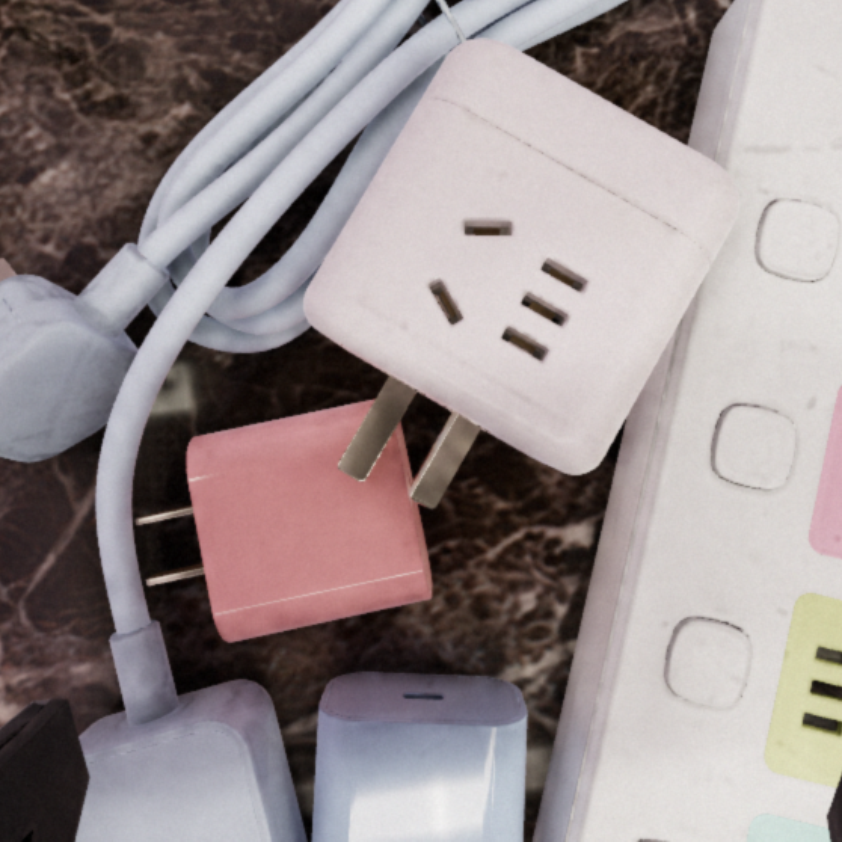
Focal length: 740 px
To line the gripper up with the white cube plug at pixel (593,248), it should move 2.1 centimetres to the right and 5.0 centimetres up.
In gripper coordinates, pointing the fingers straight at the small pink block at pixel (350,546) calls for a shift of 2.2 centimetres to the left and 1.1 centimetres down.
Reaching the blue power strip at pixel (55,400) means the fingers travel 8.3 centimetres to the left, 1.2 centimetres up and 6.4 centimetres forward.
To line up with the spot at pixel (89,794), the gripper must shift left.
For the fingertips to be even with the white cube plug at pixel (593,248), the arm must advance 5.3 centimetres.
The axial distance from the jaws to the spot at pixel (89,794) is 2.2 centimetres.
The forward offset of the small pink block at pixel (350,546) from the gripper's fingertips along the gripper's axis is 4.9 centimetres.
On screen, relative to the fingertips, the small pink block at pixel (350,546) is higher.
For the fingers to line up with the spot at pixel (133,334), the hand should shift 7.9 centimetres to the left.
